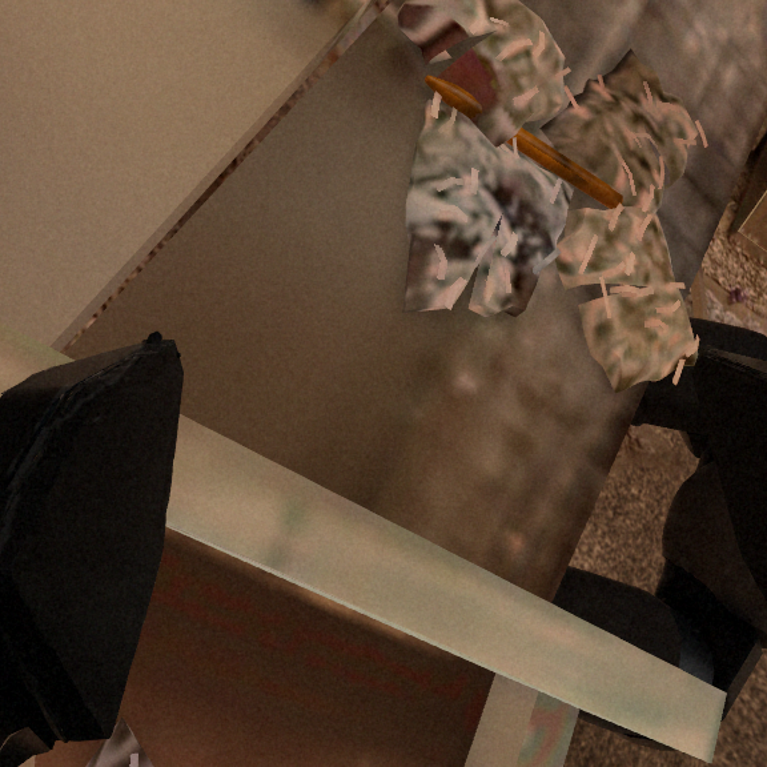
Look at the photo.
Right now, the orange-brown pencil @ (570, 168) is 201 millimetres from the gripper tips.
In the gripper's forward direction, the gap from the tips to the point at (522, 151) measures 186 millimetres.
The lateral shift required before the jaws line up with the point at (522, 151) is 47 millimetres to the right.
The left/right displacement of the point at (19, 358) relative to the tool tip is 70 millimetres to the left.
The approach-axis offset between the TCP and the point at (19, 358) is 9 millimetres.
